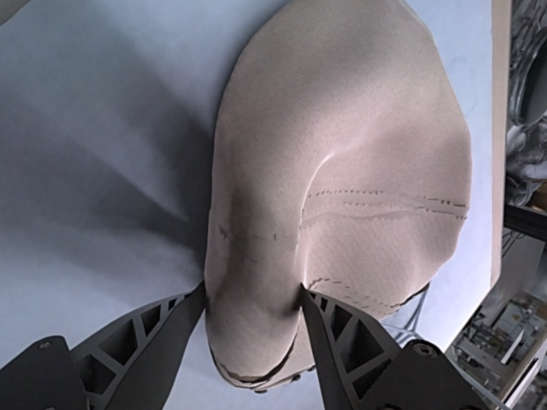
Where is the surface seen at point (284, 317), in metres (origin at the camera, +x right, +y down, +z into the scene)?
(0.004, 0.043, 0.110)

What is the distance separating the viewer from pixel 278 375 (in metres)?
0.22

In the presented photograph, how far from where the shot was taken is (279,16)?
0.12m

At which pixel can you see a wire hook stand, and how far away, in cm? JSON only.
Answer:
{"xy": [421, 305], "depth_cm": 36.4}

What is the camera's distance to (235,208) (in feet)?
0.31

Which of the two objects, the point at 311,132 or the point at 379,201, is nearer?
the point at 311,132

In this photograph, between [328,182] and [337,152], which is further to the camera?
[328,182]

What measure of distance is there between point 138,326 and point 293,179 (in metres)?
0.07

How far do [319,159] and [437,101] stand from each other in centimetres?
7.4

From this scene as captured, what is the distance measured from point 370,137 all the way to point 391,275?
8.5 centimetres

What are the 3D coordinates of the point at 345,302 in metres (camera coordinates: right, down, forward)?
(0.046, 0.062, 0.182)

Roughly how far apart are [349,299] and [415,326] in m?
0.23

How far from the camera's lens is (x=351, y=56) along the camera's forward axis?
109 millimetres

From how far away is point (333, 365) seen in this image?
0.07m

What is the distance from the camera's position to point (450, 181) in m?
0.17

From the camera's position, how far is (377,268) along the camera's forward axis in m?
0.17

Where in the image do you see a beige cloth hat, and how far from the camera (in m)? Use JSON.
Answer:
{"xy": [298, 180], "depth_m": 0.098}

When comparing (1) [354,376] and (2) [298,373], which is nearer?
(1) [354,376]

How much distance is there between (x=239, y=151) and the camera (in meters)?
0.10
